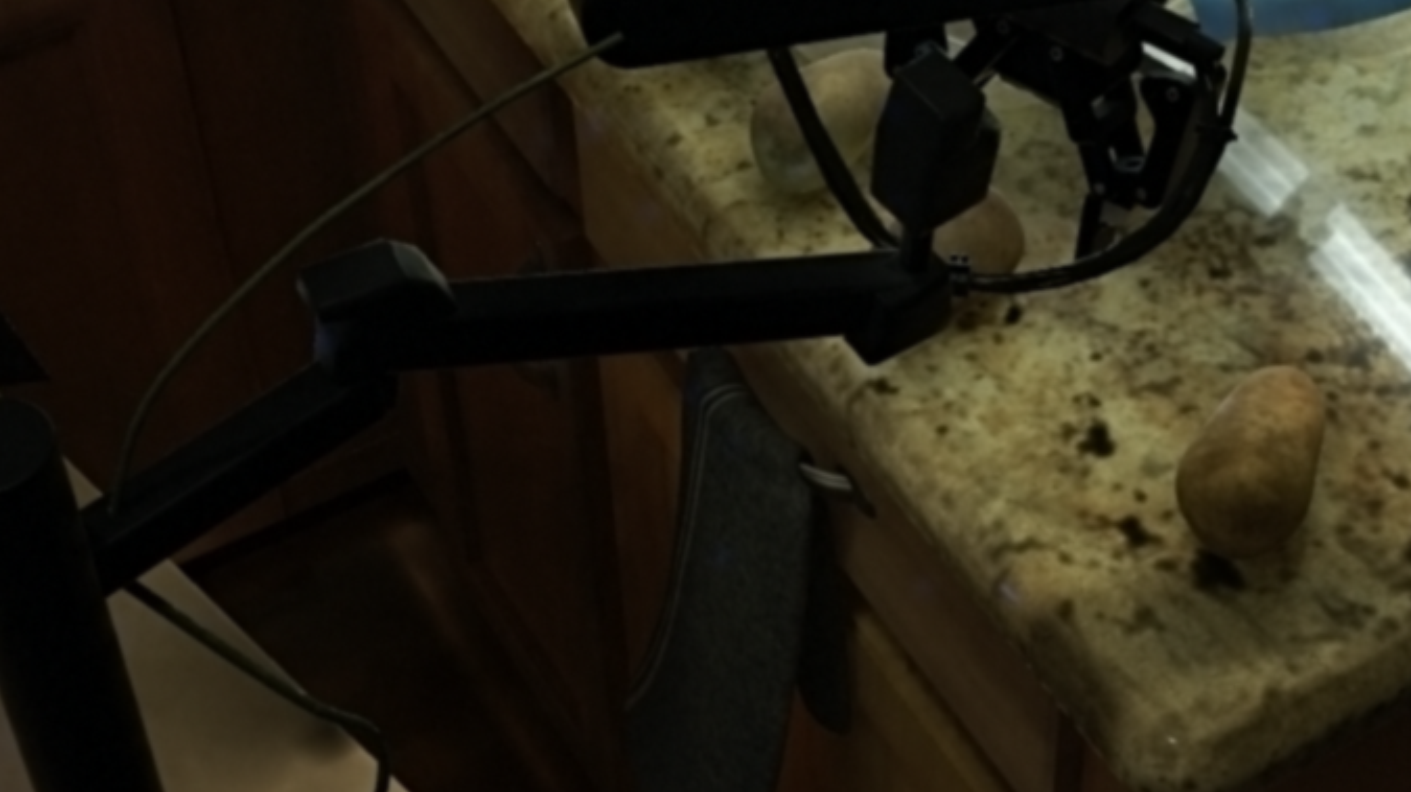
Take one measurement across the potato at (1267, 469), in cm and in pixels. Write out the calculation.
Physical size: about 5.2 cm
Edges: (1207, 422), (1310, 504)
Size in pixels = sqrt((1310 - 1207)^2 + (504 - 422)^2) = 132 px
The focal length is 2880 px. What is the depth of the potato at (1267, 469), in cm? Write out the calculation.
Depth = focal length * physical size / size in pixels = 2880 * 5.2 / 132 = 113.5 cm
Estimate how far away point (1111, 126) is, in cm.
110.8
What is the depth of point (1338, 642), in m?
1.099
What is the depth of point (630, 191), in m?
1.404
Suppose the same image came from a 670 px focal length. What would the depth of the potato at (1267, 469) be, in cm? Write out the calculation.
Depth = focal length * physical size / size in pixels = 670 * 5.2 / 132 = 26.4 cm
